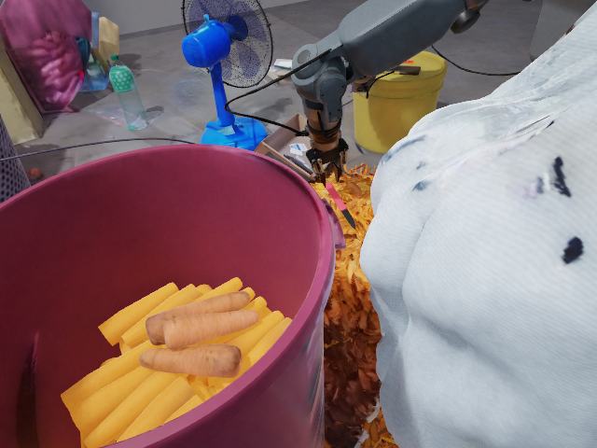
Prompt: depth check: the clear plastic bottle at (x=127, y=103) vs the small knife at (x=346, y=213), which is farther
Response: the clear plastic bottle

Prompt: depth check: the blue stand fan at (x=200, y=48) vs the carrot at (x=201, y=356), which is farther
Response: the blue stand fan

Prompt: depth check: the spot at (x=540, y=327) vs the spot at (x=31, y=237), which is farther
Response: the spot at (x=31, y=237)

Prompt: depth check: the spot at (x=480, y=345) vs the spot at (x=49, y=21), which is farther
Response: the spot at (x=49, y=21)

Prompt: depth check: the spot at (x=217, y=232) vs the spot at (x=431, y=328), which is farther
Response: the spot at (x=217, y=232)

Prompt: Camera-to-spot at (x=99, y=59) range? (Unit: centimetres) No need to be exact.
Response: 217 cm

